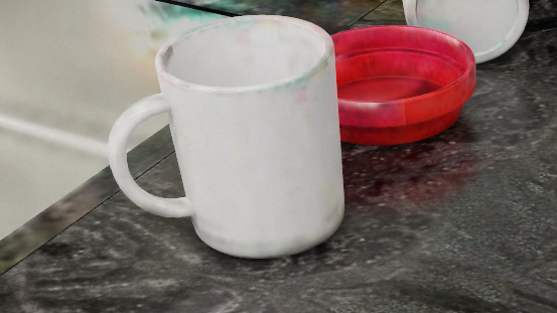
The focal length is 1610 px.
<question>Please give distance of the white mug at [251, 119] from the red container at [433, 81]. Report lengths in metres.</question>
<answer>Approximately 0.201m.</answer>
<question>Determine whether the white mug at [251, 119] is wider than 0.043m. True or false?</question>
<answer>True.</answer>
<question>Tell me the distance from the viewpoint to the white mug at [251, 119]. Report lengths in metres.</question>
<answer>Approximately 0.697m.</answer>
